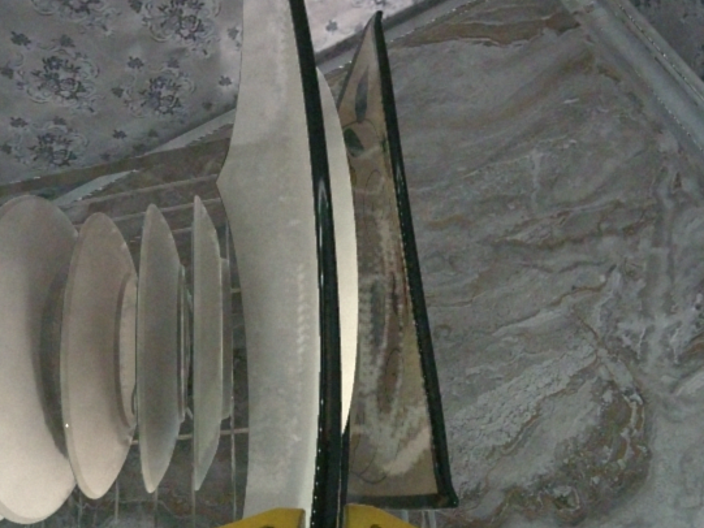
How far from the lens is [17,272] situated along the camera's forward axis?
28.0 cm

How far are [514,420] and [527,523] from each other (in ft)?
0.21

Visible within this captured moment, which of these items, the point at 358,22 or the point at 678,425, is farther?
the point at 358,22

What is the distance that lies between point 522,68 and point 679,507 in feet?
1.16

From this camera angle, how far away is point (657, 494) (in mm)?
355

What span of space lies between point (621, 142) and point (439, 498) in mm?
366

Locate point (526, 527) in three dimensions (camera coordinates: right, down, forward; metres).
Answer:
(0.115, 0.175, 0.361)

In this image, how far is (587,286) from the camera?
1.330 feet

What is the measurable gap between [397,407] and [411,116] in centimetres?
31.6

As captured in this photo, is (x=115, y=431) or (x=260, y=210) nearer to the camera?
(x=260, y=210)

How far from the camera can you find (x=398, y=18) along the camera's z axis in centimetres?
54.0

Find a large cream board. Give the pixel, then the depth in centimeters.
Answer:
(270, 169), 23.9 centimeters

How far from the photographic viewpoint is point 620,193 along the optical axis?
425 mm

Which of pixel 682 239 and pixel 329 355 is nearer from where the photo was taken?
pixel 329 355

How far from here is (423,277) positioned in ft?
1.41

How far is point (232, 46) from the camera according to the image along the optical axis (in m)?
0.48

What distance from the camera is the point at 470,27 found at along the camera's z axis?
500 millimetres

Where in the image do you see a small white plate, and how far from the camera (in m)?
(95, 406), 0.282 m

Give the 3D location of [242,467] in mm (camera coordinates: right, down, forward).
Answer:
(-83, 155, 405)
